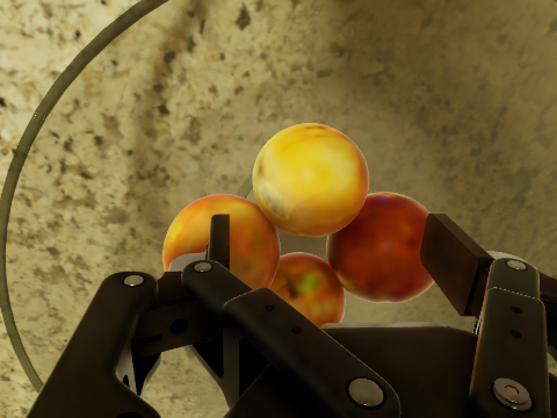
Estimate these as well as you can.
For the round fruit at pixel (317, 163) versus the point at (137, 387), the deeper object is the round fruit at pixel (317, 163).
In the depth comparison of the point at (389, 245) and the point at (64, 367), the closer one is the point at (64, 367).
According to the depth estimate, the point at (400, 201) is 22.3 cm from the camera.
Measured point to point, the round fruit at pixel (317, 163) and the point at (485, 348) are 11.9 cm apart.
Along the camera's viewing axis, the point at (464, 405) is 7.6 cm out.
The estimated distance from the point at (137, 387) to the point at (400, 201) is 16.6 cm.
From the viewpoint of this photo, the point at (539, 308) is 9.5 cm away.
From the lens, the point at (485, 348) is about 8.3 cm away.
